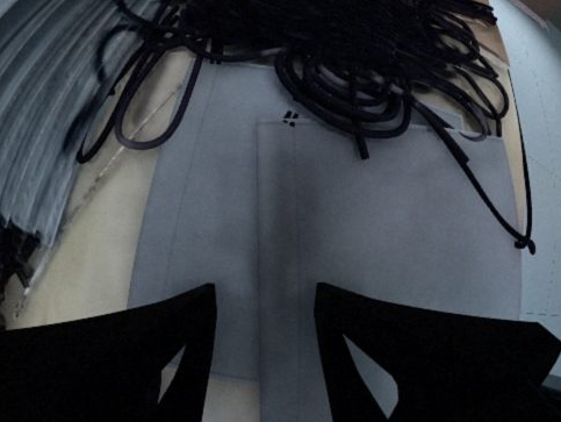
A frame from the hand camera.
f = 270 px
Input: Range to point 460,172? Report lengths in centimetres. Tell me briefly.
Output: 13.1 centimeters, roughly.
Input: Is the camera closer to point 502,213 than to point 64,365?
Output: Nope
Input: What is the direct line distance between point 502,213 and point 381,133? Report lengths in centimetres. Tell me briefly.
Output: Just about 9.9 centimeters.
Input: What's the 3D distance point 323,15 to point 230,272? Report lengths in centimetres. Tell me briefly.
Output: Just about 13.2 centimeters.
Input: How far back from the lens is point 381,133? Report lengths in centimetres. Tell me briefly.
Output: About 12.1 centimeters.
Input: What distance is point 323,15 from the camera at? Report lengths in centimetres. Tell me briefly.
Output: Around 11.2 centimeters.
Input: Please determine how far apart point 114,8 and point 460,172 are. Report lengths in centimetres. Tell me briefly.
Output: Estimated: 22.2 centimeters.
Input: Compute the depth of point 114,8 in camera coordinates. Report lengths in centimetres. Tell me briefly.
Output: About 10.7 centimeters.
